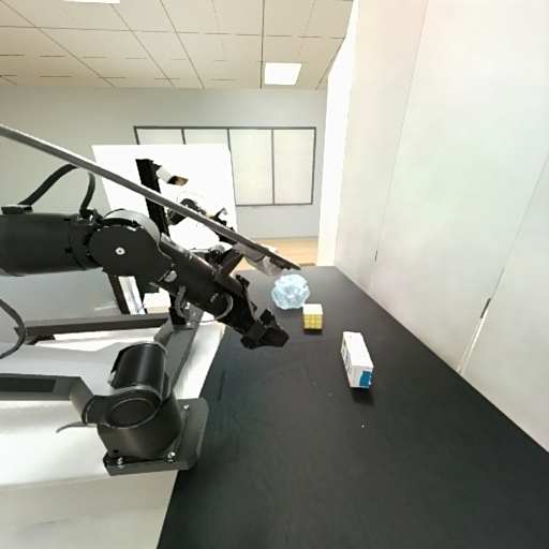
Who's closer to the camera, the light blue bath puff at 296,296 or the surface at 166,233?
The surface at 166,233.
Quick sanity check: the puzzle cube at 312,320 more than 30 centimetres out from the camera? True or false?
True.
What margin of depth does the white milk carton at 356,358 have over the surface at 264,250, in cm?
Around 32.1 centimetres.
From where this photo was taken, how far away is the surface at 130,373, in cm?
Around 24.9 centimetres.
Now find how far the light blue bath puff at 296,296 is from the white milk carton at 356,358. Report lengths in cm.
Around 30.6 centimetres.
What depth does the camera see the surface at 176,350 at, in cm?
Around 50.4 centimetres.
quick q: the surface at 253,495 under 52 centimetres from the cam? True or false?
True.
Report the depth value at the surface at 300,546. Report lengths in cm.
Around 24.3 centimetres.
